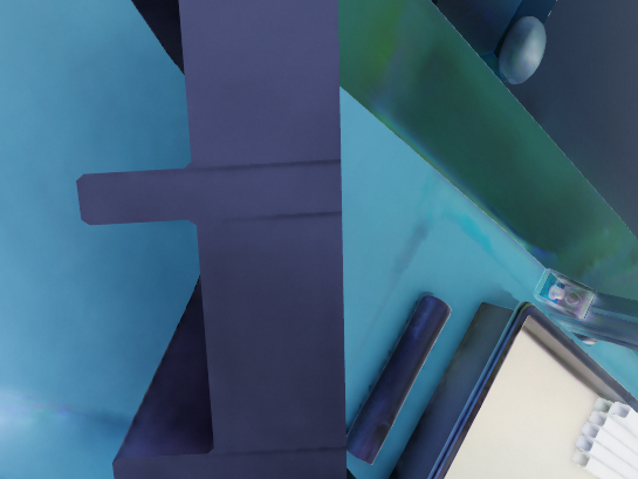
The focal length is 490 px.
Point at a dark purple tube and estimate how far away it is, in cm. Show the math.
Position in the image: (402, 370)
Edge pixels: (355, 457), (438, 298)
Size in the image = sqrt((438 - 355)^2 + (457 - 298)^2) = 179 px
Real size: about 17.7 cm
Distance from the camera = focal length * real size / size in the image = 490 * 17.7 / 179 = 48.5 cm
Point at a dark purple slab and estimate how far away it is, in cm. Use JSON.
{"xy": [227, 388], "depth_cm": 6.5}
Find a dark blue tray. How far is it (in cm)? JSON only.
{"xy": [447, 426], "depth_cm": 51.7}
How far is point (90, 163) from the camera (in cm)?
36.8
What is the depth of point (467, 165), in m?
0.623
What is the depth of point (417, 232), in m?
0.514
